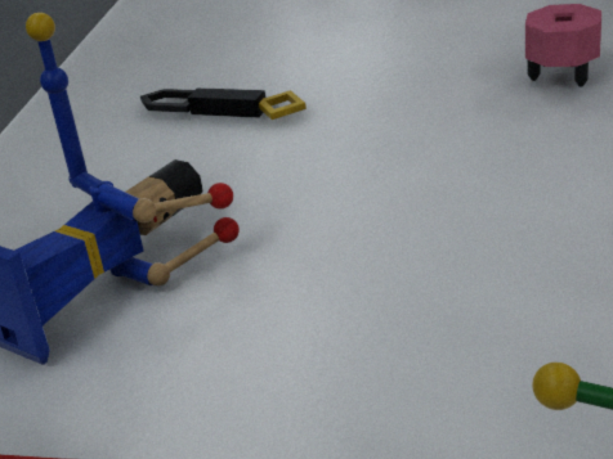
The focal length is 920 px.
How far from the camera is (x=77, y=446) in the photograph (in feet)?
0.737

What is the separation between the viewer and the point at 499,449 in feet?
0.678

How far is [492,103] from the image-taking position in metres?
0.349

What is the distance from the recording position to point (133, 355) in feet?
0.825

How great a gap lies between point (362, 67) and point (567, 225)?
5.76 inches

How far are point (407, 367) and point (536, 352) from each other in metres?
0.032

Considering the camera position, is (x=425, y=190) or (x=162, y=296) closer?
(x=162, y=296)

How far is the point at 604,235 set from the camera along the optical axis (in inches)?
10.58

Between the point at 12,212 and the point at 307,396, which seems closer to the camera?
the point at 307,396

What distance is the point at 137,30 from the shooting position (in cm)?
47.2

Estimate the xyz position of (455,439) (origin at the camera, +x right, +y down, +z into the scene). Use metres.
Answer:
(0.034, 0.048, 0.211)

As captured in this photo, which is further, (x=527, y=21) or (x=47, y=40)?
(x=527, y=21)

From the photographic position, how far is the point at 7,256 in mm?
234

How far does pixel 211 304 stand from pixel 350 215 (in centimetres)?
5.8

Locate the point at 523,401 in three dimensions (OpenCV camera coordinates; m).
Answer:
(0.051, 0.041, 0.218)

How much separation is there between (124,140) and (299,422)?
18.0cm

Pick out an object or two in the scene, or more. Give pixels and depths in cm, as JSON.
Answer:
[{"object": "pink toy block", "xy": [559, 41], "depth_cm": 33.6}, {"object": "blue drummer", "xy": [116, 215], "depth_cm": 26.9}, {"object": "link", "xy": [196, 103], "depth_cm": 37.1}]

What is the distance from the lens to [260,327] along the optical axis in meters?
0.254
